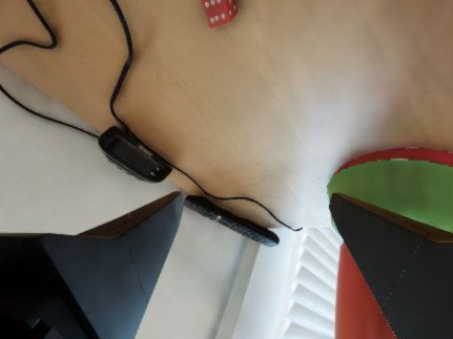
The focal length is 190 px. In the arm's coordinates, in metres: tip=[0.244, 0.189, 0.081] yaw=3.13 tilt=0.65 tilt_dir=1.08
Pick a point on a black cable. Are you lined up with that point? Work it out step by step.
Black cable: pixel (118, 11)
Going straight down, the gripper lands at: (291, 102)
Error right in the picture ≈ -0.123 m
Error up in the picture ≈ 0.052 m
Picture right, in the arm's axes = (cos(yaw), sin(yaw)) = (cos(3.13), sin(3.13)) = (-1.000, 0.012)
Picture up, in the arm's axes = (-sin(yaw), cos(yaw)) = (-0.012, -1.000)
Move = error right × picture right + error up × picture up = -0.123 × (-1.000, 0.012) + 0.052 × (-0.012, -1.000) = (0.122, -0.053) m
Target = tip + move = (0.244, 0.189) + (0.122, -0.053) = (0.366, 0.136) m
Distance to move = √(0.122² + (-0.053)²) = 0.133 m
Lined up (within 0.02 m)? 0.133 ≥ 0.02, so no
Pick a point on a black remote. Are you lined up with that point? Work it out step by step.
Black remote: pixel (208, 207)
Going straight down, the gripper lands at: (291, 102)
Error right in the picture ≈ -0.097 m
Error up in the picture ≈ -0.231 m
Picture right, in the arm's axes = (cos(yaw), sin(yaw)) = (cos(3.13), sin(3.13)) = (-1.000, 0.012)
Picture up, in the arm's axes = (-sin(yaw), cos(yaw)) = (-0.012, -1.000)
Move = error right × picture right + error up × picture up = -0.097 × (-1.000, 0.012) + (-0.231) × (-0.012, -1.000) = (0.100, 0.230) m
Target = tip + move = (0.244, 0.189) + (0.100, 0.230) = (0.344, 0.419) m
Distance to move = √(0.100² + 0.230²) = 0.251 m
Lined up (within 0.02 m)? 0.251 ≥ 0.02, so no
